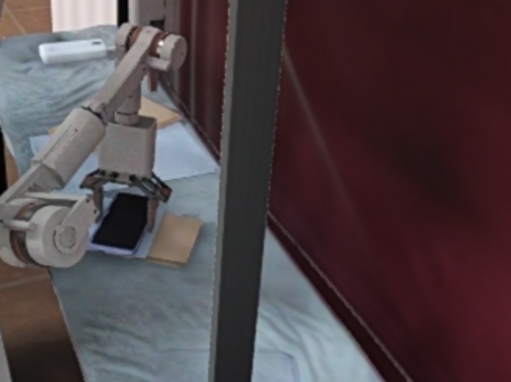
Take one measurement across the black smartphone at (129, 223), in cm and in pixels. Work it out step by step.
Physical size ≈ 7.7 cm
Endpoints: (100, 218), (147, 227)
Size in the image = √((147 − 100)² + (227 − 218)²) = 48 px
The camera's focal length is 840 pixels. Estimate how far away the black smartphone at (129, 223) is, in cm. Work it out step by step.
Distance from the camera = focal length × physical size ÷ size in the image = 840 × 7.7 ÷ 48 = 134.8 cm
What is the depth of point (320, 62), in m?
1.634
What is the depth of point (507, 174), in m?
1.242
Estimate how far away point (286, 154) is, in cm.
183.4
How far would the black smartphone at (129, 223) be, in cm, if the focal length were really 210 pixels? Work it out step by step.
Distance from the camera = focal length × physical size ÷ size in the image = 210 × 7.7 ÷ 48 = 33.7 cm
